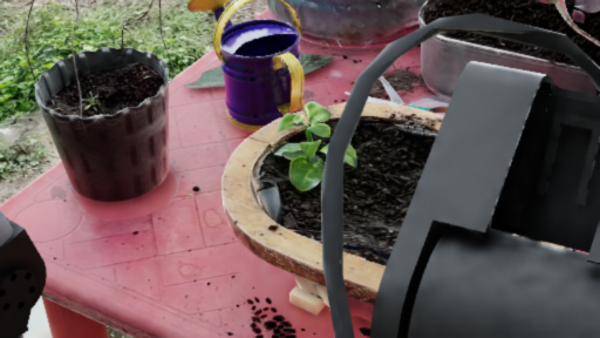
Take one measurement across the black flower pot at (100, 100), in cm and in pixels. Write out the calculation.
Real size: about 13.0 cm
Edges: (37, 100), (168, 100)
Size in pixels = 168 - 37 = 131 px
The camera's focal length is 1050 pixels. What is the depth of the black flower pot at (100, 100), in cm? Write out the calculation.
Depth = focal length * real size / size in pixels = 1050 * 13.0 / 131 = 104.2 cm
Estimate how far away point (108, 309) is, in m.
0.936
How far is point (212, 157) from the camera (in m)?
1.117
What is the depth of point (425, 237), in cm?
36.2
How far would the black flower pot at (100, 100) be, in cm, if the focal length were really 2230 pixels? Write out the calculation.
Depth = focal length * real size / size in pixels = 2230 * 13.0 / 131 = 221.3 cm
